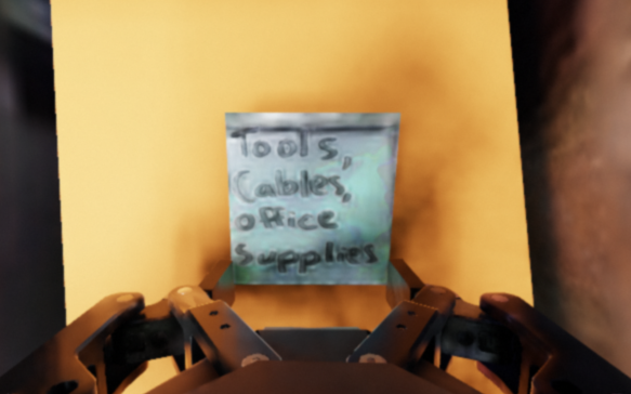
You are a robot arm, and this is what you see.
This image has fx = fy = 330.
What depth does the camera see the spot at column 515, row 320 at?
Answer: The camera is 10.1 centimeters from the spot at column 515, row 320.
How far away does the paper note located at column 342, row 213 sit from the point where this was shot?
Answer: About 15.6 centimeters.
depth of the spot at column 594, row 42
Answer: It's about 15.2 centimeters away.
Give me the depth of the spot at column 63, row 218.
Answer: Roughly 16.6 centimeters from the viewpoint.
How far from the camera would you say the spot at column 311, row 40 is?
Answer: Looks like 18.4 centimeters.
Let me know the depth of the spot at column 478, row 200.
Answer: Its depth is about 19.4 centimeters.
